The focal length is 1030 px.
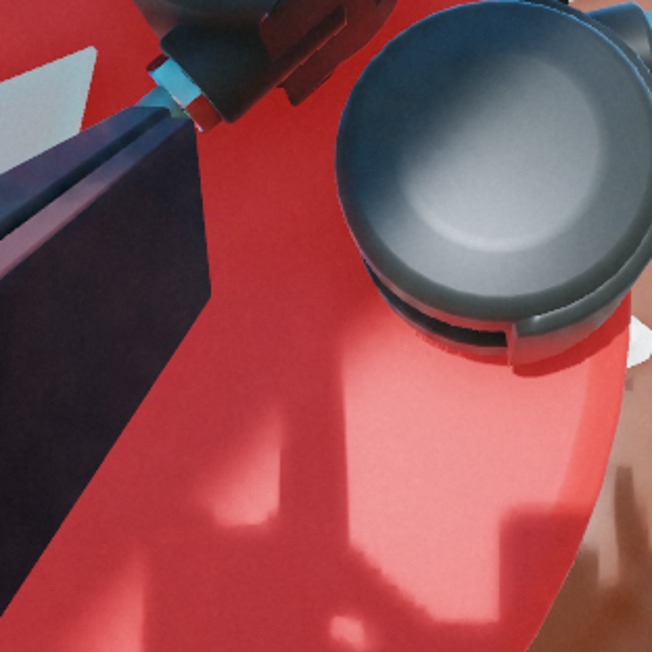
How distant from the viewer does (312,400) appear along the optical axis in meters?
0.19

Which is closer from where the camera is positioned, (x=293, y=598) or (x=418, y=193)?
(x=418, y=193)

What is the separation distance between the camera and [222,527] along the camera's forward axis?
0.19 metres

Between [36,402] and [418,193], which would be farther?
[418,193]

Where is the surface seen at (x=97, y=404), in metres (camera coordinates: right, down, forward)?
(-0.019, 0.007, 0.089)

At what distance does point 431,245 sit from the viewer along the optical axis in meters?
0.15

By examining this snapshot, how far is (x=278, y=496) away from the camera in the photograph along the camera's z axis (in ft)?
0.62

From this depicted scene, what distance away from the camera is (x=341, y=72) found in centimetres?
20.2

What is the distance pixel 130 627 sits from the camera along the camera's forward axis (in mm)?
189

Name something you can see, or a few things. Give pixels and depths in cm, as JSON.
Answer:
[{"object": "caster", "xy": [498, 118], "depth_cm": 15.0}]

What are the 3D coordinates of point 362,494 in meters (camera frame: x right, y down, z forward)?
(0.007, 0.031, 0.187)

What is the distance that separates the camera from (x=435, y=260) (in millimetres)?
149

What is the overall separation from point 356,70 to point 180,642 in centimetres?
11.2

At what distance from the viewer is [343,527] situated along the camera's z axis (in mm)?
187

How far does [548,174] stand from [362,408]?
62 mm

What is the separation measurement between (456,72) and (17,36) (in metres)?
0.10

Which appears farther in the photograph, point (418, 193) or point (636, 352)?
point (636, 352)
